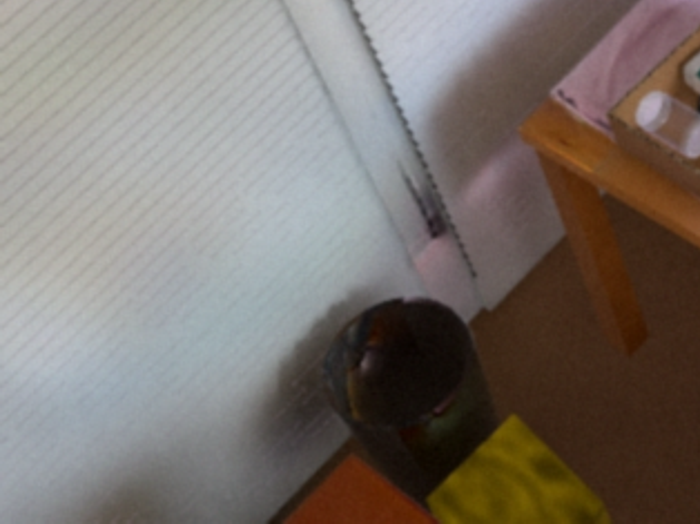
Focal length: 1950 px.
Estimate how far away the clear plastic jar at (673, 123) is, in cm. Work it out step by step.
Real span ≈ 5.5 cm
Endpoints: (663, 142), (686, 104)
Span in the image = √((686 - 663)² + (142 - 104)²) = 44 px
Distance from the camera = focal length × real span / span in the image = 1950 × 5.5 / 44 = 243.8 cm
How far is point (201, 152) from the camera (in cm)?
243.0
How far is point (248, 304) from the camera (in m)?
2.620
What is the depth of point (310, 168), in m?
2.596
